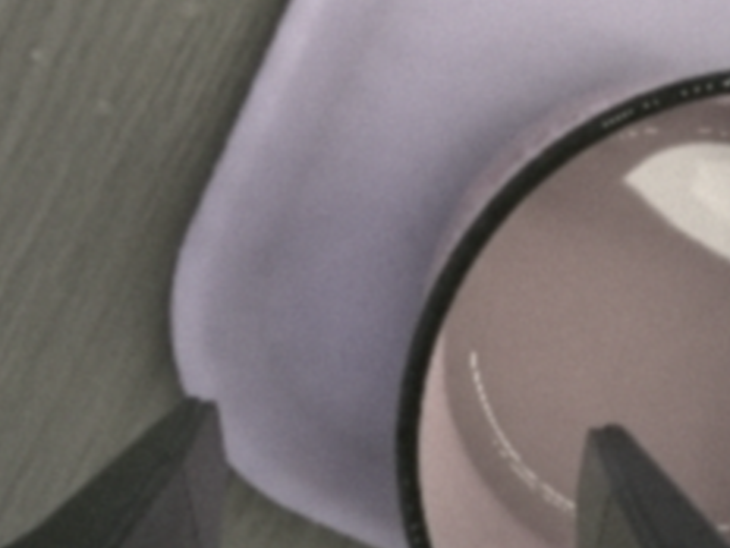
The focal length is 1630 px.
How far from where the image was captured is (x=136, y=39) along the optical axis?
268 millimetres

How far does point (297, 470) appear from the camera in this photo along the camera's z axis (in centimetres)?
26.5

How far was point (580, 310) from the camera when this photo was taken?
26.1 centimetres

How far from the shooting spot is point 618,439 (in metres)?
0.134

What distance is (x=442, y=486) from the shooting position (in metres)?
0.212

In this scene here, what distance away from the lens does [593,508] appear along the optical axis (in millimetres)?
133

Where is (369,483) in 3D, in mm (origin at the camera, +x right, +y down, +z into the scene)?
(1, 34, 268)

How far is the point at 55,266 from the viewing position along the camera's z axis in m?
0.274

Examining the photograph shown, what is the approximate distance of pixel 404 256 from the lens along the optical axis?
0.268 meters

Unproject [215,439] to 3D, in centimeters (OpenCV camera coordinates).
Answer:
(-1.3, 1.4, 14.3)

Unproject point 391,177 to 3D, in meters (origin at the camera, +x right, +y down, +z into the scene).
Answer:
(0.004, -0.016, 0.266)

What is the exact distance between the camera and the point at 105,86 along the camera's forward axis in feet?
0.883
